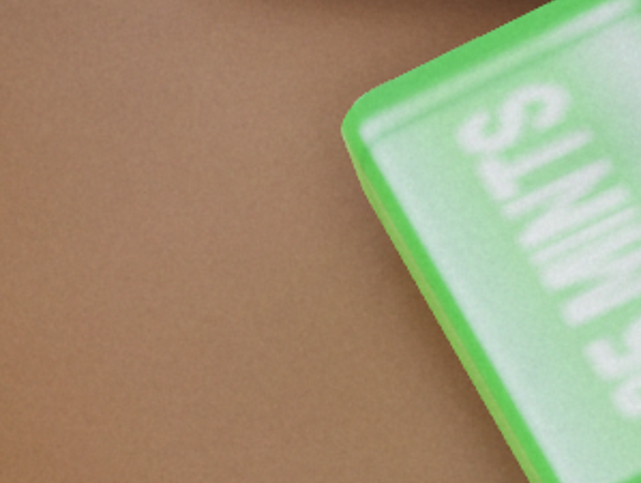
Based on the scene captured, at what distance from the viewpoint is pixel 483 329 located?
2.057 ft

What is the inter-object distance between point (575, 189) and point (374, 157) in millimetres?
30

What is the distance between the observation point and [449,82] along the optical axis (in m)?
0.65

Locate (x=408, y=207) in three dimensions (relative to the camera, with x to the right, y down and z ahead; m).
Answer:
(0.012, -0.005, 0.643)

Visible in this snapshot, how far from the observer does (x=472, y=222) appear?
638 mm

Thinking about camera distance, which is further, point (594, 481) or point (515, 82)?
point (515, 82)

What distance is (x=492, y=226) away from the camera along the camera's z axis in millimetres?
637

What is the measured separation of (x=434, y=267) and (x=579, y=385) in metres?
0.03

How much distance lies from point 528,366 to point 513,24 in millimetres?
59

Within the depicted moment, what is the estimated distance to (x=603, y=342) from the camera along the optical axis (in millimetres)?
620

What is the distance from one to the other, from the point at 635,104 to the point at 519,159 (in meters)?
0.02

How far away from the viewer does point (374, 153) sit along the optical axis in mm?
651

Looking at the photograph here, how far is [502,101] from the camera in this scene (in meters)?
0.65

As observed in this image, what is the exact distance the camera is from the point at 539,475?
0.61m

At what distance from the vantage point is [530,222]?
2.085 ft

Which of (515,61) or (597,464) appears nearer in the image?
(597,464)

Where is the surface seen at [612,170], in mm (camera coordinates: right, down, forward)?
(39, -9, 638)

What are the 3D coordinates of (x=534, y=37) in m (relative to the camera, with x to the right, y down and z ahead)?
(0.029, -0.028, 0.655)

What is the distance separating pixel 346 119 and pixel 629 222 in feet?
0.15
